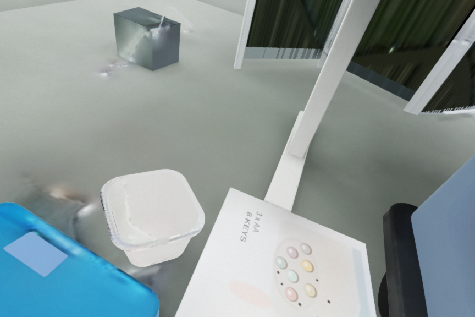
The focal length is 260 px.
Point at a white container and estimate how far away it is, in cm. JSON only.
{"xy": [145, 209], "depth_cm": 54.6}
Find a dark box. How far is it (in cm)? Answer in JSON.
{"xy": [133, 45], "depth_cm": 101.8}
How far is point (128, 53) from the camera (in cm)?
104.6
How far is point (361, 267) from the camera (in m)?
0.390
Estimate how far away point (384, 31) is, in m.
1.235
